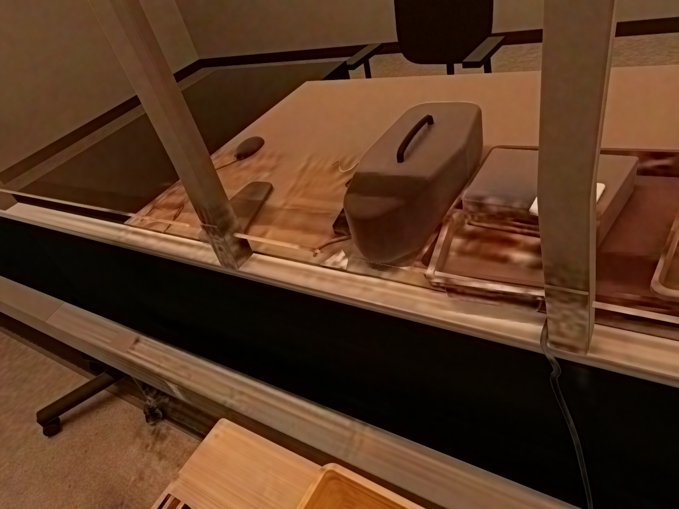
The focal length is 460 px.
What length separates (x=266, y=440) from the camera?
0.99 meters

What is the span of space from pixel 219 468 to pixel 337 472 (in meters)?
0.33

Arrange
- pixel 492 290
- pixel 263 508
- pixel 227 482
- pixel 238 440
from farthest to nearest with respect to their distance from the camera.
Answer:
pixel 238 440 → pixel 227 482 → pixel 263 508 → pixel 492 290

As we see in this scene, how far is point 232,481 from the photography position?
933mm

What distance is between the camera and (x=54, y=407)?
167.2 centimetres

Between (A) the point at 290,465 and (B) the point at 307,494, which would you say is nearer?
(B) the point at 307,494

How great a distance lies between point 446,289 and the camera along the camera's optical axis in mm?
659

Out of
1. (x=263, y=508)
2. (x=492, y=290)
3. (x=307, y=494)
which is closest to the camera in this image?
(x=492, y=290)

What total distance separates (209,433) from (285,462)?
20.5 centimetres

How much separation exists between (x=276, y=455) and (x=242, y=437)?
9.7 cm

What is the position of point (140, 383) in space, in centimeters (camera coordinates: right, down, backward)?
(-70.8, 45.9, -163.7)

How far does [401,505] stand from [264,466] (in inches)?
13.83

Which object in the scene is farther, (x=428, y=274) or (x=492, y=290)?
(x=428, y=274)

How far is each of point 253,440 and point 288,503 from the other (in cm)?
16.6

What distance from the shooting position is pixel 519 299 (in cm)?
61.5

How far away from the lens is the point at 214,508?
89.9 cm

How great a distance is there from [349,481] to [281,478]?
222 mm

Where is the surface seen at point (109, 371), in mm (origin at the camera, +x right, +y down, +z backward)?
(-858, 435, -1709)

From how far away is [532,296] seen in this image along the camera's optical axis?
0.57 m

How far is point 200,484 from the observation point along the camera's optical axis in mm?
944

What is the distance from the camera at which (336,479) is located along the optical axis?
2.546ft

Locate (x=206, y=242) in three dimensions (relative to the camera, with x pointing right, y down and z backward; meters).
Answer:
(-0.276, -0.025, -0.954)

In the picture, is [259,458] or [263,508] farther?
[259,458]
